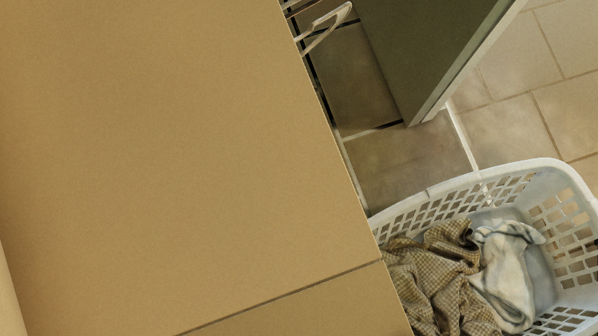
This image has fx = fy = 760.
farther from camera: point [435, 329] or point [250, 19]? Tell me briefly.
That's point [435, 329].
Find the depth of the white towel at [512, 239]. I need it in cm. No need to be exact. Tell me briefly.
I'd estimate 188 centimeters.
Which of point [424, 147] and point [98, 29] is at the front, depth-wise? Tell me briefly.
That's point [98, 29].
Say the depth of point [560, 197]. I need it in cm. No need to be exact. Tell me briefly.
Its depth is about 198 centimeters.
Quick one: depth of point [515, 198] (cm)? No need to be exact. Tell me briefly.
The camera is 190 centimeters from point [515, 198].
What's the range from the camera to point [398, 259] (cm)? No need to be exact. Tell me briefly.
Depth: 182 centimeters.
